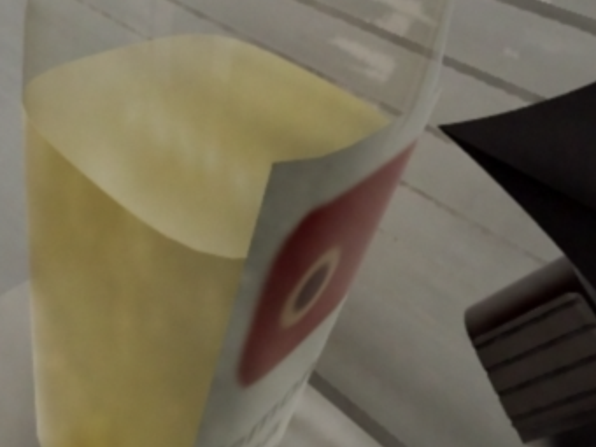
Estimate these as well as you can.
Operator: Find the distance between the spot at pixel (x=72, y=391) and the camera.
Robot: Estimated at 4 in.
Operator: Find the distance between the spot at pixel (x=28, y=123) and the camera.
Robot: Estimated at 3 in.
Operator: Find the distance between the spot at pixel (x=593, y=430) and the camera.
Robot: Estimated at 4 in.
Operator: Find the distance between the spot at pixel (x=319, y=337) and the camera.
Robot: Estimated at 5 in.
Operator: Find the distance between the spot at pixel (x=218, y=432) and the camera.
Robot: Estimated at 4 in.
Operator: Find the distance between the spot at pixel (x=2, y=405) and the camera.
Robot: Estimated at 6 in.
